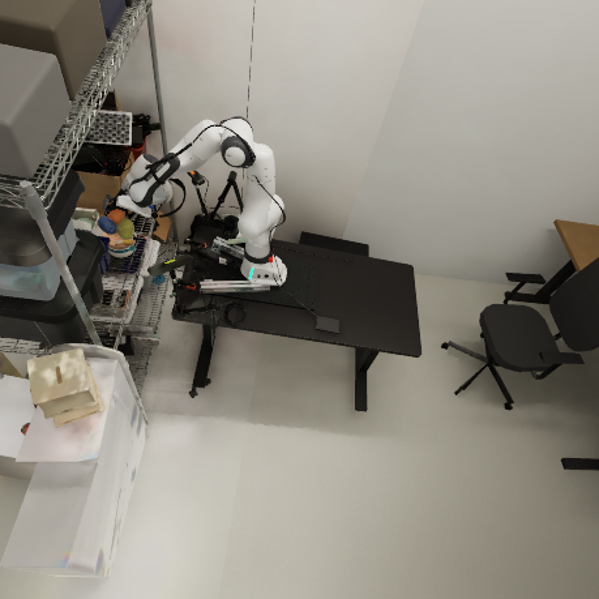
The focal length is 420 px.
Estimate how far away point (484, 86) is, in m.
2.177
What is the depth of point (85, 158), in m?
1.968
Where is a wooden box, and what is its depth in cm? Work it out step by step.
Location: (76, 388)
Opposite edges: (54, 353), (68, 412)
Apparent size = sqrt((68 - 54)^2 + (412 - 353)^2) = 61 px
Physical size: about 20.1 cm
Depth = focal length * physical size / apparent size = 420 * 20.1 / 61 = 138.4 cm
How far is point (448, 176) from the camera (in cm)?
263.6
